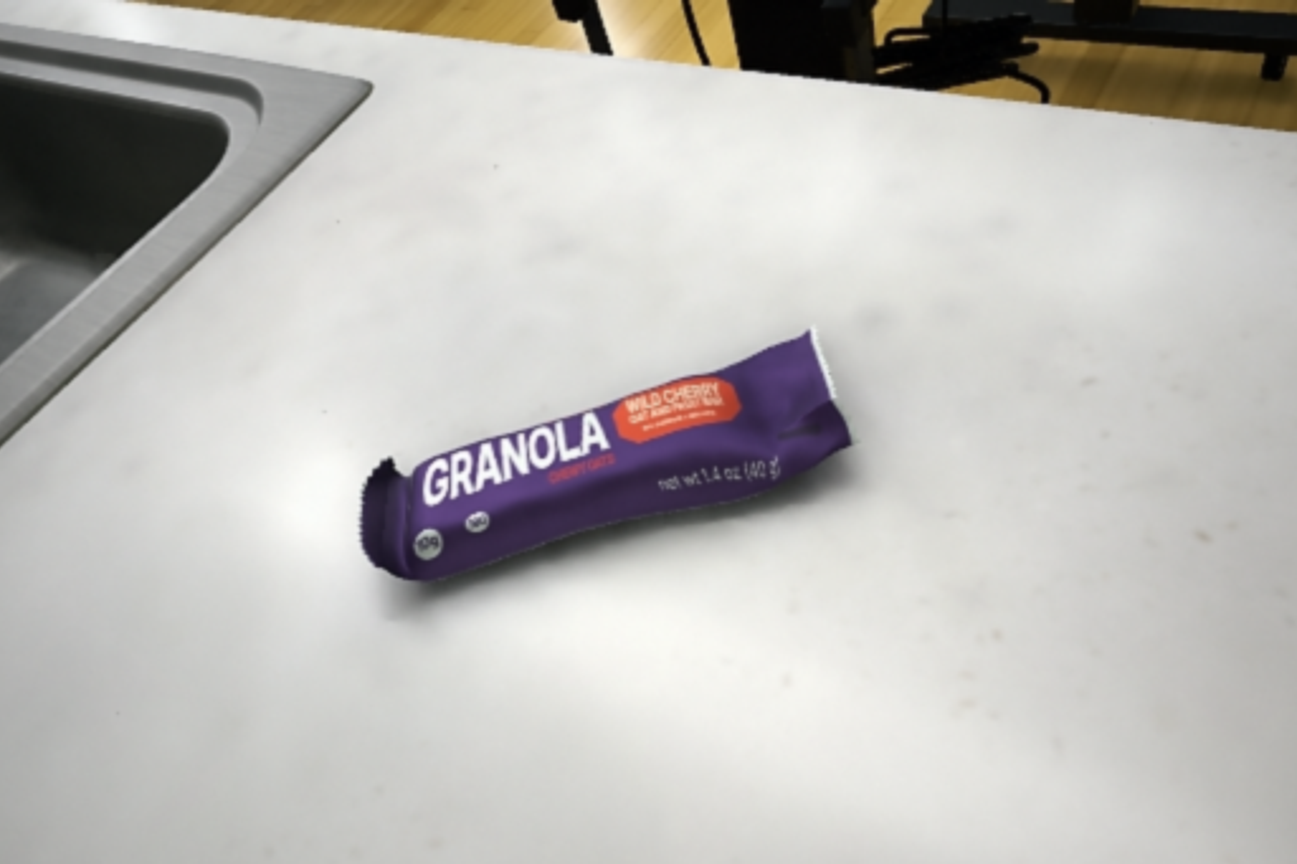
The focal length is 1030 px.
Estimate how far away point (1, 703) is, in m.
0.310
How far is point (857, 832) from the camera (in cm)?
22.8
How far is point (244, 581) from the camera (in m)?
0.317
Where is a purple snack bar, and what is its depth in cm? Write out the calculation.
Location: (469, 518)
Edges: (359, 541), (833, 395)
Apparent span = √((833 − 359)² + (541 − 395)²) = 496 px
Actual span ≈ 13.9 cm
Distance = focal length × actual span / apparent span = 1030 × 13.9 / 496 = 28.9 cm
